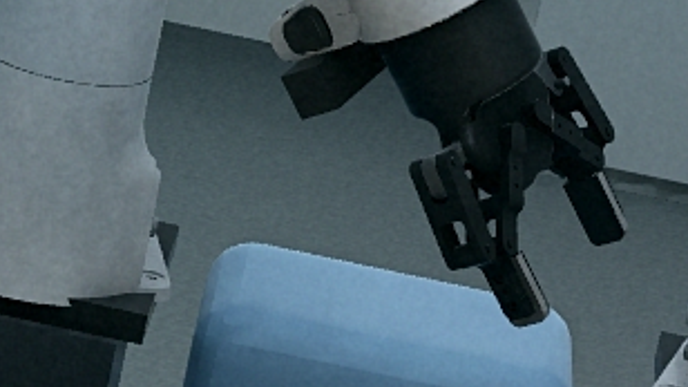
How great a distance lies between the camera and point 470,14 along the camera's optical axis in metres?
2.168

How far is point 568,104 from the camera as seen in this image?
2.265 meters

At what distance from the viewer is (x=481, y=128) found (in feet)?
7.178

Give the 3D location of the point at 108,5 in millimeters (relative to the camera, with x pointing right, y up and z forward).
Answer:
(-144, 115, 2669)

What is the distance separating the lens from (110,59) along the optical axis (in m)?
2.682

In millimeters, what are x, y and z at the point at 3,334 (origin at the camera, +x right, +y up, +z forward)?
(-212, -88, 2708)

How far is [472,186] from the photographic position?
2.210m

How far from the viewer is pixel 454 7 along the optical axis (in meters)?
2.159

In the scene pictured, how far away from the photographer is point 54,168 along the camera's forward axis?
2.693 metres

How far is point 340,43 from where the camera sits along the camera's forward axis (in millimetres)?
2200

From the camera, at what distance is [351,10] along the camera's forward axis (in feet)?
7.151
